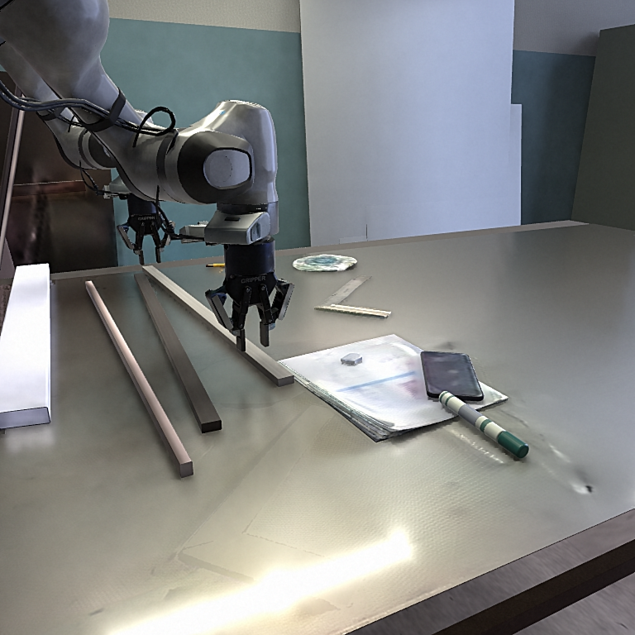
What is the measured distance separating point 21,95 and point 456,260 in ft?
4.832

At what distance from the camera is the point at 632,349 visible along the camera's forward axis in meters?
0.962

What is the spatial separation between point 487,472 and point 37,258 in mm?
2048

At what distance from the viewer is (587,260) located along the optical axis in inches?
62.77

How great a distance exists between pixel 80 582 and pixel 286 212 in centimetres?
227.1

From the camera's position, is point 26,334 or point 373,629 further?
point 373,629

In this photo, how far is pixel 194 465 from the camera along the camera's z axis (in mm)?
629

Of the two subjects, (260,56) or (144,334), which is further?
(260,56)

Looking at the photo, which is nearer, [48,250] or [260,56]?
[48,250]

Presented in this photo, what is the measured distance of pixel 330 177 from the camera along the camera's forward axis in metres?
2.536

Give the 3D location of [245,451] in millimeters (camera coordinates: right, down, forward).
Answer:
(-86, 160, 657)

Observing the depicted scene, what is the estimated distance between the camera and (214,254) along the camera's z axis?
252.5 cm

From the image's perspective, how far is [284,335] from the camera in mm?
1022

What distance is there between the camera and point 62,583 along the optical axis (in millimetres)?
468

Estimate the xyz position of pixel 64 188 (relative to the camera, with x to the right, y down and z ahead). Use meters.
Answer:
(-0.972, -0.498, 2.121)

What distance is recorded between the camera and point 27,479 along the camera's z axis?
0.605 m

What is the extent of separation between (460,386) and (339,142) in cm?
195.4

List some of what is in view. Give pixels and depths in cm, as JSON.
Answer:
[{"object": "light grey bar", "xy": [285, 377], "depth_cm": 82.0}, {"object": "dark phone", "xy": [448, 365], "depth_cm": 86.5}, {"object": "long white bar", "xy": [30, 405], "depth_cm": 71.2}]
